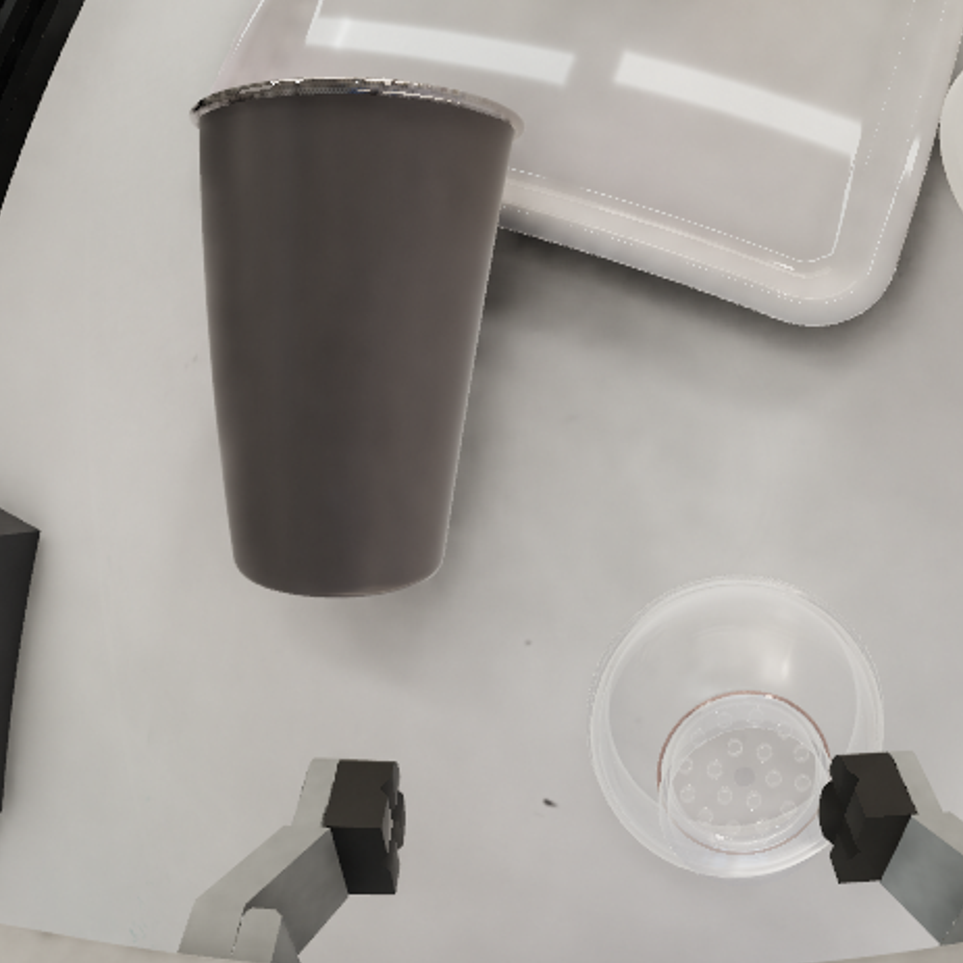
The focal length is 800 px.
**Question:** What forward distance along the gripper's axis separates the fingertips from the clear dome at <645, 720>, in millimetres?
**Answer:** ~49 mm

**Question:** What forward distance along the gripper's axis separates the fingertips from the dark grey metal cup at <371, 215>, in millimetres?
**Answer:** ~81 mm

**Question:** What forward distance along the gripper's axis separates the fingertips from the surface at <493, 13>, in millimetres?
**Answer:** ~195 mm

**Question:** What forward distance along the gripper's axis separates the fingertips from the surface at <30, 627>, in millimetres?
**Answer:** ~141 mm

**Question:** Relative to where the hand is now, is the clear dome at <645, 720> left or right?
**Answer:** Right

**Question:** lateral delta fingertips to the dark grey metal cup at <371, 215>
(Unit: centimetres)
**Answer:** 5.0 cm left

